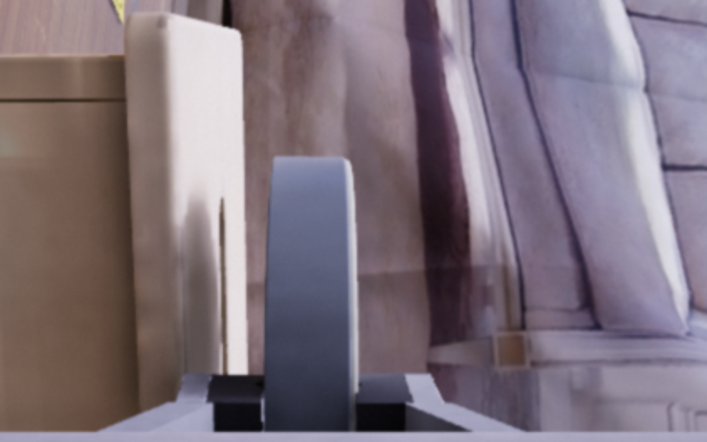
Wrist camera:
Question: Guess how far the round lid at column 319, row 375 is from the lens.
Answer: Around 15.7 cm.

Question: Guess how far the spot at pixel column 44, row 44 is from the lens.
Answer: Around 46.0 cm.

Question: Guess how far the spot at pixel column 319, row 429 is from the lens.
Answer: Around 15.7 cm.

